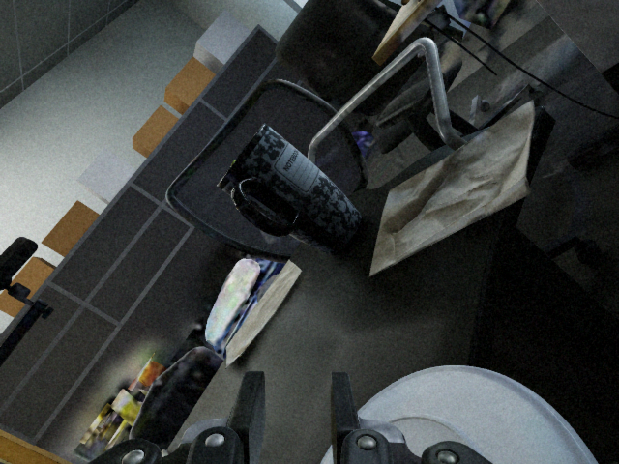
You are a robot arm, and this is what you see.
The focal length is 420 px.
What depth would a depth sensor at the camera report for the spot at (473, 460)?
Roughly 97 mm from the viewpoint.

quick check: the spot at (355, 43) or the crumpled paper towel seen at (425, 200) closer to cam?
The crumpled paper towel seen at (425, 200) is nearer the lens.

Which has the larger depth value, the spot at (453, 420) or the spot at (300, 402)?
It's the spot at (300, 402).

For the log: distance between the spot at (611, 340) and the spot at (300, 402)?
328 mm or so.

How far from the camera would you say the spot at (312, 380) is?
It's 352 mm away.

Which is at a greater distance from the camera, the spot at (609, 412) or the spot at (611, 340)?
The spot at (609, 412) is more distant.

